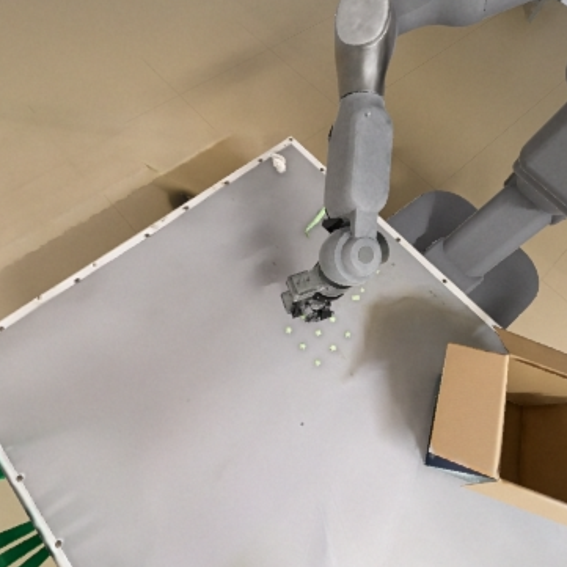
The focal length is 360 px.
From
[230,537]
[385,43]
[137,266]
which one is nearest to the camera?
[385,43]

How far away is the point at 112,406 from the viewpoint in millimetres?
737

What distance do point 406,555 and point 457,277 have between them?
80.2cm

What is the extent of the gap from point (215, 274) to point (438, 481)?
0.668 meters

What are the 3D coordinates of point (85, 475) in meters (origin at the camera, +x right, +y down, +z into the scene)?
(-0.385, 0.372, 0.686)

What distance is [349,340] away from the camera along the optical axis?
2.781ft

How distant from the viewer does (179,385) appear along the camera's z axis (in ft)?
2.516

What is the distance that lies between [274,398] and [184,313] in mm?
282

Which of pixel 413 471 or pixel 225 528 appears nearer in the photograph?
pixel 225 528

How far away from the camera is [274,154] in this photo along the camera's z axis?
1.012m

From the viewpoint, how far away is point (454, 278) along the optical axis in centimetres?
118.3

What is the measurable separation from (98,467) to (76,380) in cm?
18.0

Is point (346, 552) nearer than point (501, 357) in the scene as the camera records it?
No

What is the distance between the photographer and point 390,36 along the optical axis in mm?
522

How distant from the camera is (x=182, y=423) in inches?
29.13

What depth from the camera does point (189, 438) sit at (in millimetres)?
730

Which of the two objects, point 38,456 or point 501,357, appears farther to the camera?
point 38,456

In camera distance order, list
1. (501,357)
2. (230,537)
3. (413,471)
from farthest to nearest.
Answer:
(413,471)
(230,537)
(501,357)

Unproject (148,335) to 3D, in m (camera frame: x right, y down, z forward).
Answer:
(-0.306, 0.117, 0.799)

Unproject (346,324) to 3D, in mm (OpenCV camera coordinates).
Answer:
(150, 98, 861)

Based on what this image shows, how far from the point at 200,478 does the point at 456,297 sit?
734 mm

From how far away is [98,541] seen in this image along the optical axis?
0.650 metres

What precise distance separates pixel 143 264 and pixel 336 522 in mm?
699
